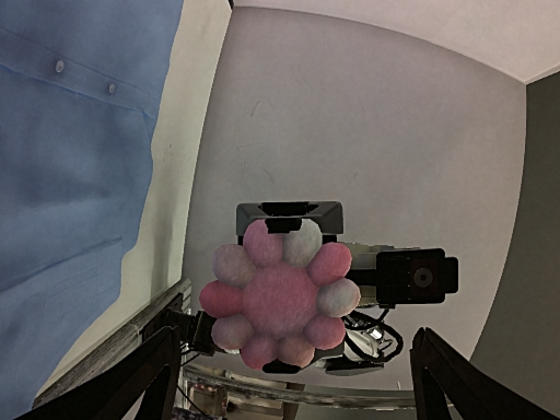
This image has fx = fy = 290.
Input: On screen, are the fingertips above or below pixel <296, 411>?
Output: Above
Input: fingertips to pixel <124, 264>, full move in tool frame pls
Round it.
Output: Left: 26 cm; down: 16 cm; forward: 24 cm
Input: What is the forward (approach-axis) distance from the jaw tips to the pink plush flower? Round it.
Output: 1 cm
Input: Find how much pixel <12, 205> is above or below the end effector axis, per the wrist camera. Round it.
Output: Up: 2 cm
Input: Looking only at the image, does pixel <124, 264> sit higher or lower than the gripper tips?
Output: Higher
